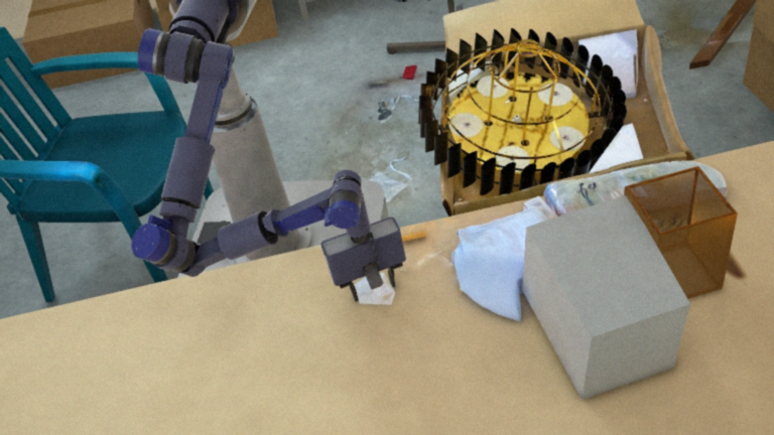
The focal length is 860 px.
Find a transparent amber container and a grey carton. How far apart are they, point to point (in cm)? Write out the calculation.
Transparent amber container: pixel (706, 239), depth ≈ 152.0 cm
Grey carton: pixel (600, 334), depth ≈ 138.7 cm
Difference across the image ≈ 26.7 cm
Depth difference = 152.0 - 138.7 = 13.3 cm
Distance = √(difference across the image² + depth difference²) = √(26.7² + 13.3²) = 29.8 cm
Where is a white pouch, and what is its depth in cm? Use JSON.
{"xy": [502, 258], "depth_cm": 170.0}
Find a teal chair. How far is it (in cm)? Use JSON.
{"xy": [122, 185], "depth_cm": 271.4}
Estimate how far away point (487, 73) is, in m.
2.336
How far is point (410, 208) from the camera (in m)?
3.094
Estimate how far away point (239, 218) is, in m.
2.448
